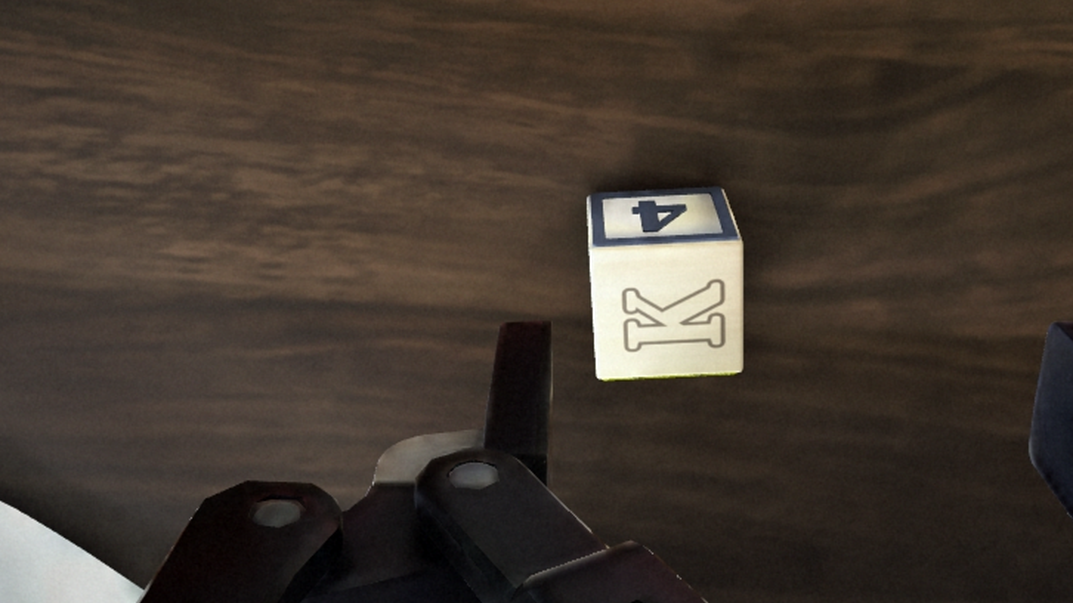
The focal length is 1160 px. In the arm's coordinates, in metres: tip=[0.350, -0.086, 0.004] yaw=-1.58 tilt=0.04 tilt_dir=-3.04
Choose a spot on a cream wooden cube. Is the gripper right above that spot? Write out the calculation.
Cream wooden cube: pixel (652, 278)
Where the gripper would land: (710, 174)
Offset right in the picture: about -0.014 m
Offset up in the picture: about -0.010 m
Picture right, in the arm's axes = (cos(yaw), sin(yaw)) = (cos(-1.58), sin(-1.58)) = (-0.009, -1.000)
Picture up, in the arm's axes = (-sin(yaw), cos(yaw)) = (1.000, -0.009)
Move = offset right * picture right + offset up * picture up = -0.014 * (-0.009, -1.000) + (-0.010) * (1.000, -0.009) = (-0.010, 0.014) m
Target = tip + move = (0.350, -0.086) + (-0.010, 0.014) = (0.340, -0.072) m
Distance to move = sqrt((-0.010)^2 + 0.014^2) = 0.017 m
Lined up (within 0.02 m)? 0.017 < 0.02, so yes
